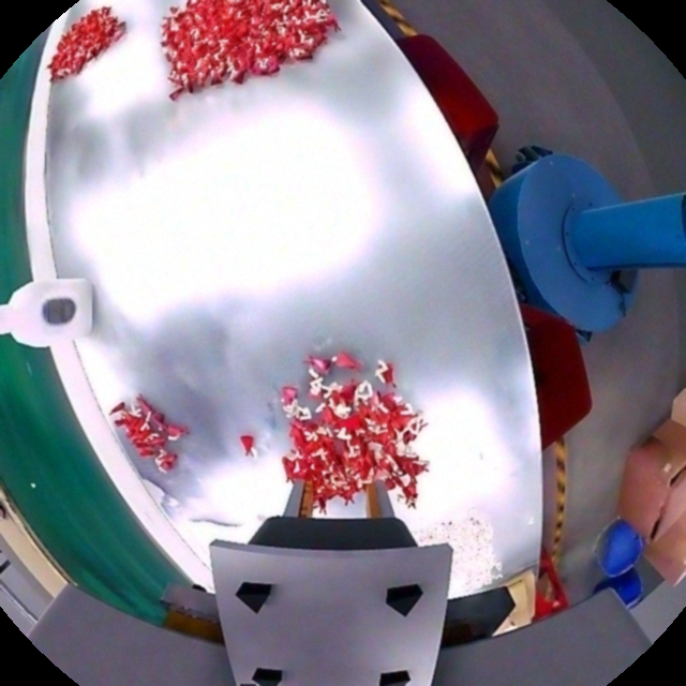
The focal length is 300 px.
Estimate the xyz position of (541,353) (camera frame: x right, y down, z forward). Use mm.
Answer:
(390, 20, 495)

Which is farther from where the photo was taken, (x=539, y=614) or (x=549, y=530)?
(x=549, y=530)

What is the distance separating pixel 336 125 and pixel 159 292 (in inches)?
5.76

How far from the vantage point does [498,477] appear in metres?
0.181

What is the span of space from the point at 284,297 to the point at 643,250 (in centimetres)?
75.3

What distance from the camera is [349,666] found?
0.021 m

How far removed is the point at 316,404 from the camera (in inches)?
6.73

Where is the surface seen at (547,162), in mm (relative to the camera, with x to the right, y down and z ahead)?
(575, -509, 591)

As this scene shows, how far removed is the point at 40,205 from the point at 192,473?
27.2cm

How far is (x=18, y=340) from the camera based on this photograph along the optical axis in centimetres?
10.0

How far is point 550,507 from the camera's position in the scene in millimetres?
1108

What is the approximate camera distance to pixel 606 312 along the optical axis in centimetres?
66.5

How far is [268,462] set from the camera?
0.587ft

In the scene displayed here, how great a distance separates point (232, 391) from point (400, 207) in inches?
5.70

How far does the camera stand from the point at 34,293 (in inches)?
4.13

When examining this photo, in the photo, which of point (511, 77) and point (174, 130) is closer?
point (174, 130)

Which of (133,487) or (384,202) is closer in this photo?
(384,202)
